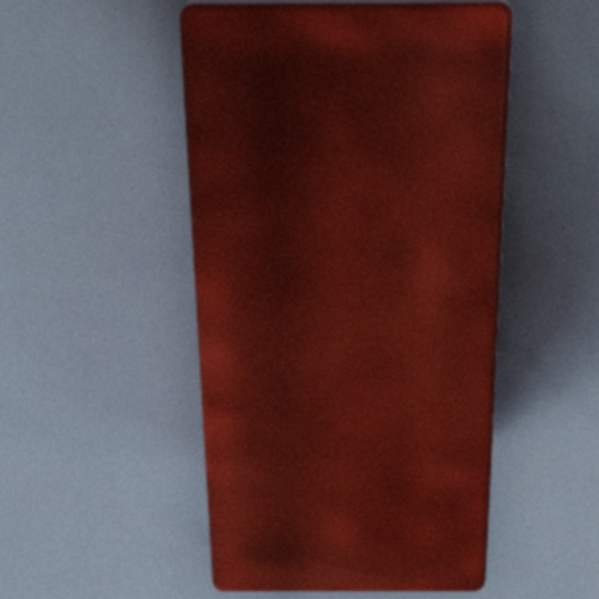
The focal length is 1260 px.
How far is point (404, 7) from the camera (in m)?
0.10
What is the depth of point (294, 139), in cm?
11.0
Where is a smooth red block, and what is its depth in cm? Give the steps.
Location: (329, 115)
Edge pixels: (194, 272), (500, 272)
Size in pixels = 500 - 194 = 306 px
Actual size ~ 2.8 cm
Depth = focal length * actual size / size in pixels = 1260 * 2.8 / 306 = 11.5 cm
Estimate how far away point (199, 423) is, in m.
0.15
